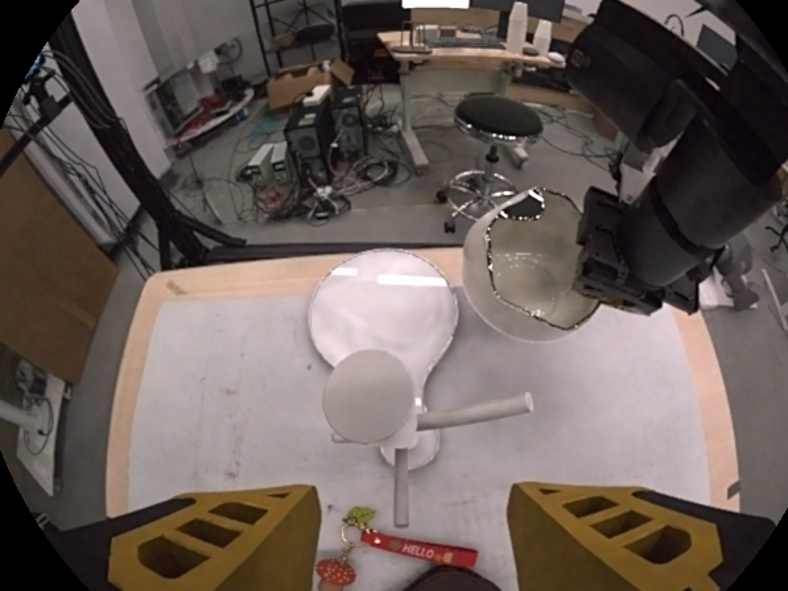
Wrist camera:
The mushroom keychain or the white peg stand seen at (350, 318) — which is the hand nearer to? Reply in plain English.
In the comparison of the mushroom keychain and the white peg stand seen at (350, 318), the gripper's nearest is the mushroom keychain.
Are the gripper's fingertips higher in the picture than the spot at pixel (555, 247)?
No.
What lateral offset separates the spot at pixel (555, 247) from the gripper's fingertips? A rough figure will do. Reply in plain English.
The left/right displacement of the spot at pixel (555, 247) relative to the tool tip is 15 cm right.
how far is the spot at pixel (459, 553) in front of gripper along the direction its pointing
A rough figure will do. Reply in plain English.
The approach-axis offset between the TCP and the spot at pixel (459, 553) is 12 cm.
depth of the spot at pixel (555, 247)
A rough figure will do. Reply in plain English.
Looking through the camera, the spot at pixel (555, 247) is about 29 cm away.
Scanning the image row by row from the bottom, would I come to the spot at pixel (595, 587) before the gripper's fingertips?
Yes.
